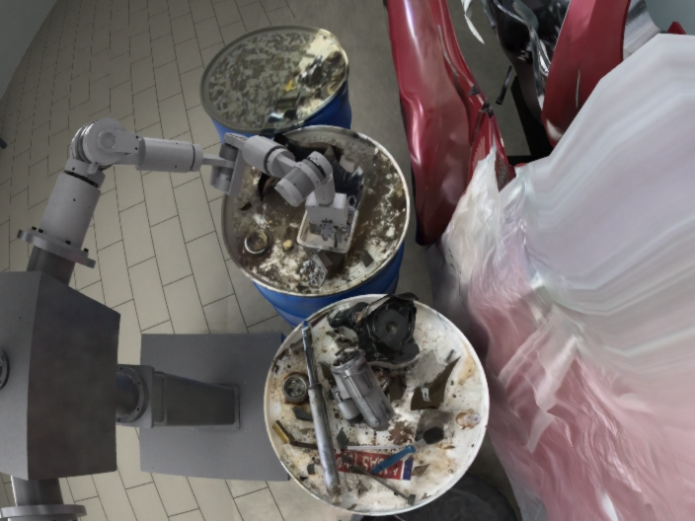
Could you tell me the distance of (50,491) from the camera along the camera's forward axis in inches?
20.53

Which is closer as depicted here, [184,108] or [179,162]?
[179,162]

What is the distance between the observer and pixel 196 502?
1.754 meters

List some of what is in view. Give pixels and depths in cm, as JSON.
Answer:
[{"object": "silver shock absorber", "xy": [334, 483], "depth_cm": 97.7}, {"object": "silver starter motor", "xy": [367, 396], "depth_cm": 98.5}, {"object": "black cover", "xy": [392, 337], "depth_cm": 106.9}]

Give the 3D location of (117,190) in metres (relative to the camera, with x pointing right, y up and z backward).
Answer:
(-1.426, 0.403, -2.372)

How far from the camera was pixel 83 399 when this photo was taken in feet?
2.072

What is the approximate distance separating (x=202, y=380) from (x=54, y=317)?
1.047m

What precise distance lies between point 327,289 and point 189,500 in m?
1.414

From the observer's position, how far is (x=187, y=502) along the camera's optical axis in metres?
1.756

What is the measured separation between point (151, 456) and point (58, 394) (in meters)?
1.095

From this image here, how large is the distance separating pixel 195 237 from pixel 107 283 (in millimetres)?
599

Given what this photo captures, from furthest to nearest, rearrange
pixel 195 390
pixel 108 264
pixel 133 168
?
pixel 133 168, pixel 108 264, pixel 195 390

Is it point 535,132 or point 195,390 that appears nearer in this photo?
point 195,390

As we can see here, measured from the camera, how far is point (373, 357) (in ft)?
3.493

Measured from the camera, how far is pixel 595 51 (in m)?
0.681

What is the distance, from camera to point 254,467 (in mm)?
1439

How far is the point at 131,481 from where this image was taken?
5.880ft

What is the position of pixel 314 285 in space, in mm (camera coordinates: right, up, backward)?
(-93, -71, -1205)
